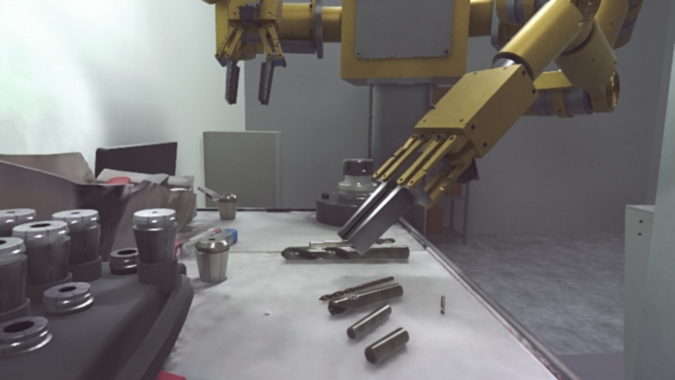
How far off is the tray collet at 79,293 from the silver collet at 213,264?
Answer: Around 135 millimeters.
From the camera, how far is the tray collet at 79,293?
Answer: 240 millimeters.
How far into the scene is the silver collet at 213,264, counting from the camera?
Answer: Approximately 369 millimeters.
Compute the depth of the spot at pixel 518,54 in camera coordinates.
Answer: Its depth is about 422 millimeters.
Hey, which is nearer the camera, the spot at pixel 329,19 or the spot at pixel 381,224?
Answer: The closer one is the spot at pixel 381,224.
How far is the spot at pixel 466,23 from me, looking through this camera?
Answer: 946 millimeters or so.
